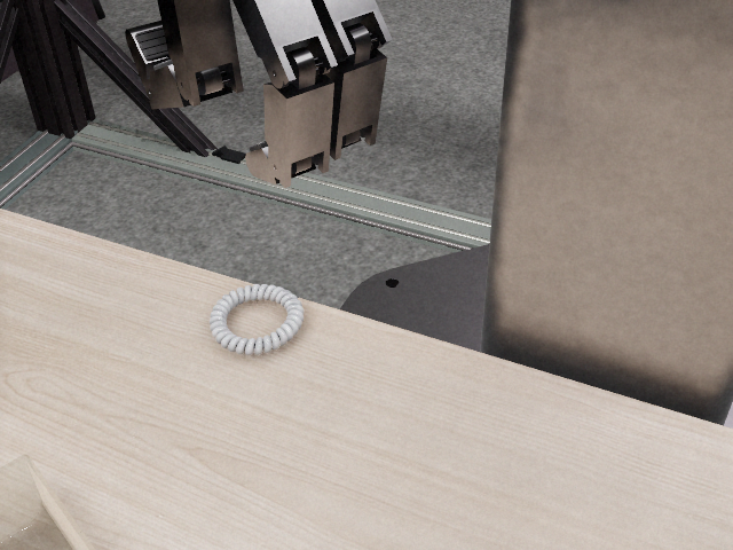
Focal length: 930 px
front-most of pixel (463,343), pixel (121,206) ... Pixel (463,343)
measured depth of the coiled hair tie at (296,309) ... 21 in
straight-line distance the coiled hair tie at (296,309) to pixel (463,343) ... 13 in
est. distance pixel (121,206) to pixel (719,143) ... 54 in
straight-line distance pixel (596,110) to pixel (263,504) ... 9 in
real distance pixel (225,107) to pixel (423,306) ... 44 in
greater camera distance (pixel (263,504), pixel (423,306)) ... Pixel (423,306)
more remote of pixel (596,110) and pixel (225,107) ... Pixel (225,107)
